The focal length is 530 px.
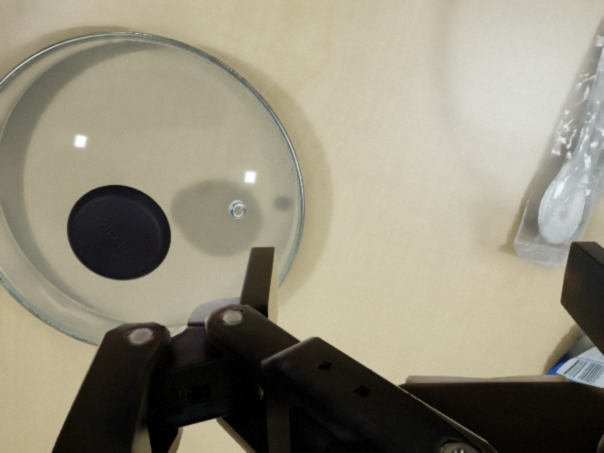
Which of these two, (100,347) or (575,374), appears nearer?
(100,347)

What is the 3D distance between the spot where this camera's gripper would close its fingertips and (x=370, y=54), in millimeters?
201

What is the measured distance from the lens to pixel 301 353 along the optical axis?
94 millimetres

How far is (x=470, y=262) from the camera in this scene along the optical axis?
387mm

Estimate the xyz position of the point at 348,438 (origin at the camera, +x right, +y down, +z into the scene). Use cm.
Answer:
(0.7, 3.2, 8.0)

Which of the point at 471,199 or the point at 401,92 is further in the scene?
the point at 471,199

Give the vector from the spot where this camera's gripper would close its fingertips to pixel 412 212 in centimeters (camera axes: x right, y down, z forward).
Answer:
(4.3, -1.9, 20.0)

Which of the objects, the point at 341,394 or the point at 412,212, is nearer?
the point at 341,394

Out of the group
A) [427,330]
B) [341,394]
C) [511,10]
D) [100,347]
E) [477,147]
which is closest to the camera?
[341,394]

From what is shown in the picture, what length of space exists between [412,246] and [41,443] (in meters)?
0.329

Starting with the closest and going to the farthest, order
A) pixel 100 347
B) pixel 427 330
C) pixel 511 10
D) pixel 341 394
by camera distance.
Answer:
1. pixel 341 394
2. pixel 100 347
3. pixel 511 10
4. pixel 427 330

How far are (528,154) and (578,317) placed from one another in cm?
23.8

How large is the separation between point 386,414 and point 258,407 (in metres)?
0.048

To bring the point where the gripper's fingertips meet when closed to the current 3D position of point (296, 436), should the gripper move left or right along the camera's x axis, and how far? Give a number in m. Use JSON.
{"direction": "left", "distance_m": 0.036}

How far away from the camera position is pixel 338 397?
83mm

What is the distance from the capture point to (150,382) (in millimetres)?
98

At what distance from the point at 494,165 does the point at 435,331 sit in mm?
133

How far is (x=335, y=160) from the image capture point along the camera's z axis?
355 millimetres

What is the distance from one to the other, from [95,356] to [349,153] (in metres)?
0.273

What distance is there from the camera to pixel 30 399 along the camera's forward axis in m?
0.403

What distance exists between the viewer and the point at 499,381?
3.81 inches

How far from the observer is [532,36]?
0.336 meters

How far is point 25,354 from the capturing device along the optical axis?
390 mm

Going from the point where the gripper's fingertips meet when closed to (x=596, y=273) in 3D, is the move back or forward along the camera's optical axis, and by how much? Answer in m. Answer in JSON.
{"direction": "back", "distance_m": 0.031}

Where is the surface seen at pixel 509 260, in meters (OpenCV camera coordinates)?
(0.153, 0.025, 0.388)

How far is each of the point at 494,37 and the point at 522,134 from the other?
0.068m

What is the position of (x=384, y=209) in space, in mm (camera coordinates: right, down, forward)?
(58, -12, 369)
